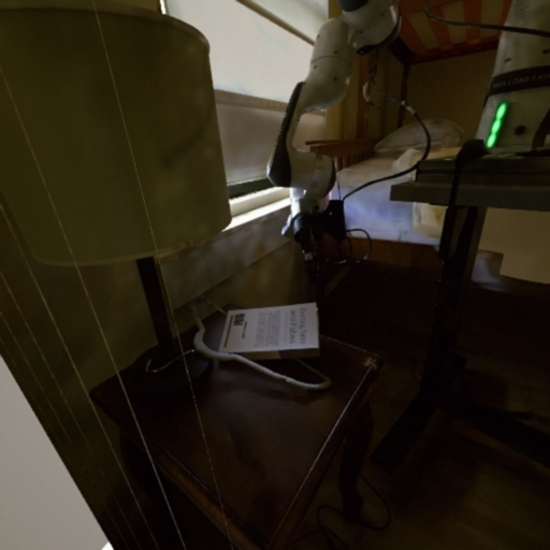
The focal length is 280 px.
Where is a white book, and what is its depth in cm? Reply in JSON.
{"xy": [294, 327], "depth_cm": 56.5}
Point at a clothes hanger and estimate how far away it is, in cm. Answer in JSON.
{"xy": [202, 348], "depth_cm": 54.3}
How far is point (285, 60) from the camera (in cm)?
96.6
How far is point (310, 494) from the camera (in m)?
0.34
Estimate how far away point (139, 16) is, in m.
0.25
